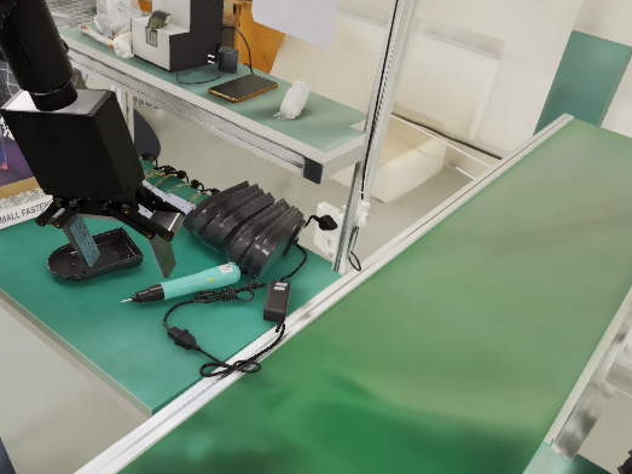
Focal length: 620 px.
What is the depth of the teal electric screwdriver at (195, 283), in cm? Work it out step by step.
Actual size ≈ 23.0 cm
Opposite edges: (132, 302), (240, 270)
Apparent size = √((240 - 132)² + (302 - 270)²) = 113 px
Depth = focal length · actual size / apparent size = 620 · 23.0 / 113 = 126.2 cm
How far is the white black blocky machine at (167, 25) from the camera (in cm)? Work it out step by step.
Actual size ≈ 19.3 cm
Opposite edges: (130, 25), (222, 25)
Apparent size = 222 - 130 = 92 px
Depth = focal length · actual size / apparent size = 620 · 19.3 / 92 = 130.1 cm
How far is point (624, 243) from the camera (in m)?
1.712
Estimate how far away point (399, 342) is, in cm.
126.0
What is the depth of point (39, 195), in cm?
147.8
